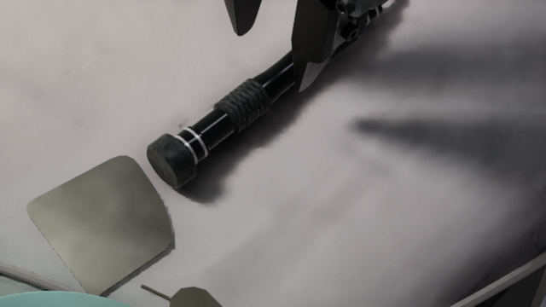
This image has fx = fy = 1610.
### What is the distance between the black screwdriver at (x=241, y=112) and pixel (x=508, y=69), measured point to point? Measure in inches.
3.8

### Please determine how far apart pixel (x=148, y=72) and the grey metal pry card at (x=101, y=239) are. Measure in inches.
2.6

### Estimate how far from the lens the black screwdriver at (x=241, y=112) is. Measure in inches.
20.9

